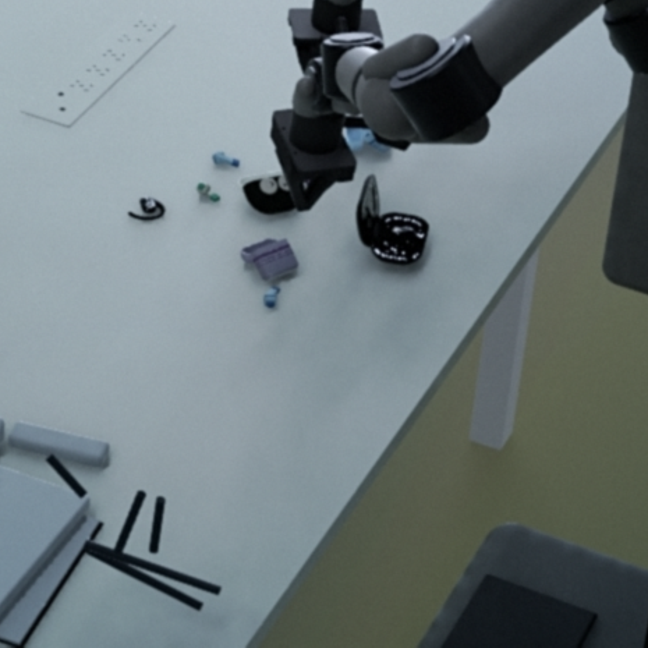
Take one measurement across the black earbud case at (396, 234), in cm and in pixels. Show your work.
Real size ≈ 9.6 cm
Opposite edges: (358, 201), (420, 256)
Size in pixels = √((420 − 358)² + (256 − 201)²) = 83 px
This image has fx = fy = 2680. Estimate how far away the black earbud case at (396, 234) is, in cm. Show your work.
Distance = focal length × real size ÷ size in pixels = 2680 × 9.6 ÷ 83 = 310.0 cm
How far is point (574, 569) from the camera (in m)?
3.390
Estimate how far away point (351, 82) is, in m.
2.579
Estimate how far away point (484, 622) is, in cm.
329.0
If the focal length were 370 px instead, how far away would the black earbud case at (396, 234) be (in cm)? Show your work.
Distance = focal length × real size ÷ size in pixels = 370 × 9.6 ÷ 83 = 42.8 cm
